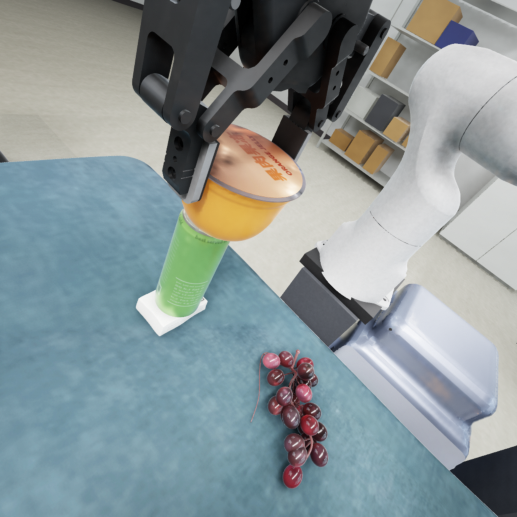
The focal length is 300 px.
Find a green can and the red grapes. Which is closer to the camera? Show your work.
Green can: pixel (191, 265), depth ≈ 30.3 cm
Red grapes: pixel (276, 404), depth ≈ 33.4 cm
Depths: 30.3 < 33.4
Closer to the camera: green can
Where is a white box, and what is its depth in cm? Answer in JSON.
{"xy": [149, 312], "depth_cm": 36.2}
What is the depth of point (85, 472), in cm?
25.4
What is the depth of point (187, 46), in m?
0.09
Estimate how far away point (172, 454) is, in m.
0.29
